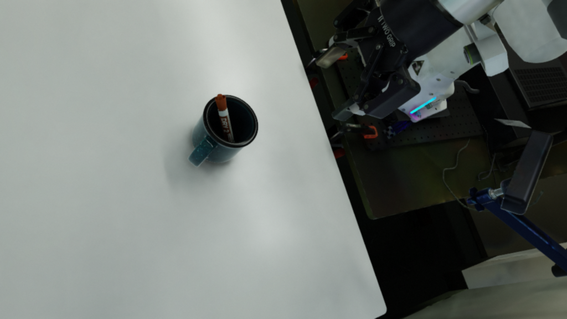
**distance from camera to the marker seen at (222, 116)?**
It's about 0.742 m away.

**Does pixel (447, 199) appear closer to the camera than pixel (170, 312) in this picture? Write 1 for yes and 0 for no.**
0

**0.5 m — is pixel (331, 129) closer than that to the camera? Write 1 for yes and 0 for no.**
0

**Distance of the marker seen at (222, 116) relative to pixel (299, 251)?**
About 0.300 m apart.

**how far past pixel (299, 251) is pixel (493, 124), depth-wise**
0.385 m.

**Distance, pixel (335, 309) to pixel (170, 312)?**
It's about 0.316 m.

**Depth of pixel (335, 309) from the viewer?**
0.799 m from the camera.

